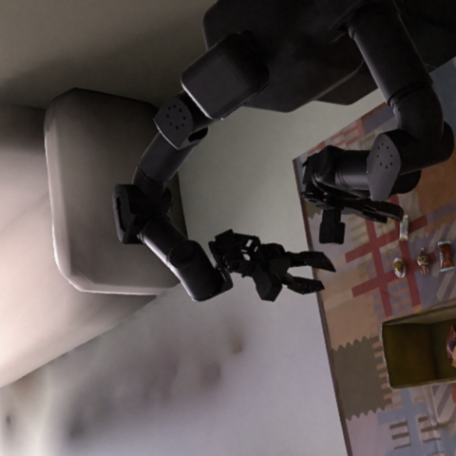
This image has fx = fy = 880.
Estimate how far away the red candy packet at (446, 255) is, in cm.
194.9
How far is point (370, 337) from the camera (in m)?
2.062
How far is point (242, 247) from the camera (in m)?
1.927
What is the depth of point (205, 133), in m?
1.903
